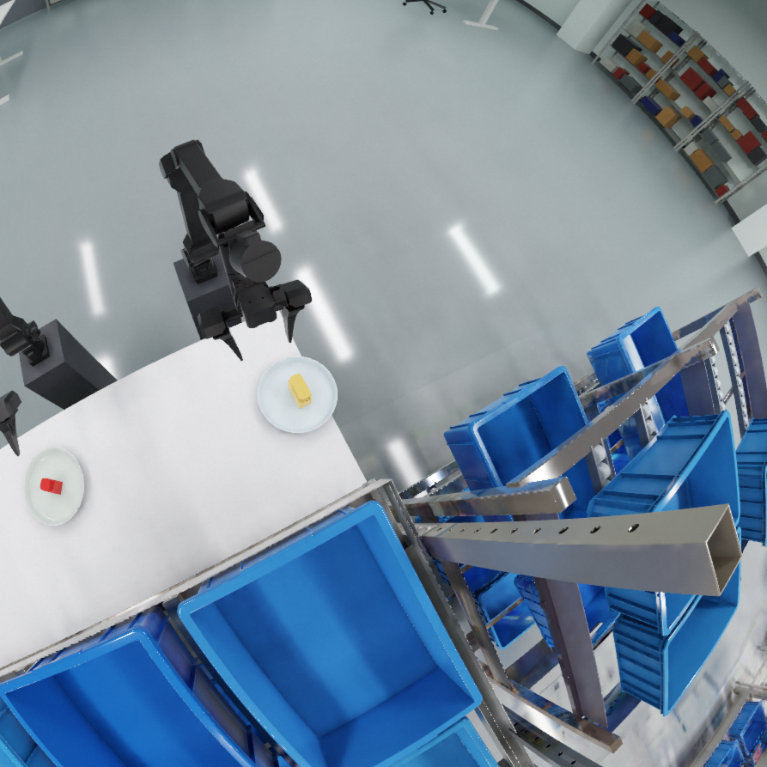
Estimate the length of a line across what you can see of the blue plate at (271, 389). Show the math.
Physical size ~ 18.4 cm
Edges: (257, 394), (337, 394)
Size in the image = 337 - 257 = 80 px
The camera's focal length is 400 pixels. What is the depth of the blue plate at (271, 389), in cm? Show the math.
Distance from the camera = focal length * physical size / size in the image = 400 * 18.4 / 80 = 92.0 cm
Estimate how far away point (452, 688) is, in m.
0.694
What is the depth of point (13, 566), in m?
0.615
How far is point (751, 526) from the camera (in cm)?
88.4
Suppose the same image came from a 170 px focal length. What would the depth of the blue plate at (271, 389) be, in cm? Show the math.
Distance from the camera = focal length * physical size / size in the image = 170 * 18.4 / 80 = 39.1 cm
